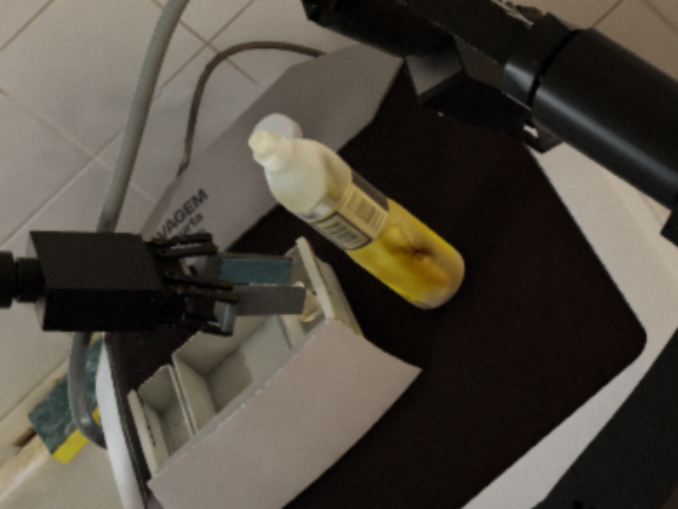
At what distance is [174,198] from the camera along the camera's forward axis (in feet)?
8.280

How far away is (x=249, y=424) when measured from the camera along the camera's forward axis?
7.390ft

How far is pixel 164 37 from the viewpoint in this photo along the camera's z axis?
8.000 feet

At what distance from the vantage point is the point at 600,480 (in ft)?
5.098

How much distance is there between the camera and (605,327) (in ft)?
7.066

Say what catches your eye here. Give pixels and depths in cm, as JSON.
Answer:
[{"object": "yellow detergent bottle", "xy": [421, 275], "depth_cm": 224.2}, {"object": "grey drain hose", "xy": [145, 105], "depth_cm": 245.7}]

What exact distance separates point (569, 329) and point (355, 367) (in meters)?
0.182

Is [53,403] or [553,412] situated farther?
[53,403]

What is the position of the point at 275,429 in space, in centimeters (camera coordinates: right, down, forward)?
(-5.1, 14.1, 225.4)

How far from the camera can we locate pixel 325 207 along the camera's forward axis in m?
2.163

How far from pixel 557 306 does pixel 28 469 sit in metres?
0.734

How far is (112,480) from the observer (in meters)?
2.770

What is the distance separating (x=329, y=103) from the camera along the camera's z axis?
2.468 m

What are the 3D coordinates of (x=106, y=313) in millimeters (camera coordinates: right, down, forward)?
(-184, 47, 2226)

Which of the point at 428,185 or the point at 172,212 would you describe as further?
the point at 172,212

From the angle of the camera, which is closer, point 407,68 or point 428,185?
point 407,68

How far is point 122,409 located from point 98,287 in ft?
0.937

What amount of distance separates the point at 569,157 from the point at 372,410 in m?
0.264
